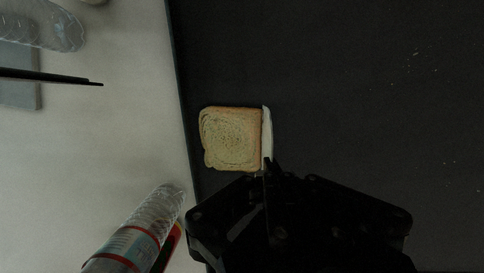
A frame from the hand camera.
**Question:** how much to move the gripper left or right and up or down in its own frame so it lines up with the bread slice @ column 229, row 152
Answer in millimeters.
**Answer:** 51mm left; 13mm down

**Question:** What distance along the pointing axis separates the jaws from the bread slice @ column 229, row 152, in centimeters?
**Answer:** About 6.9cm

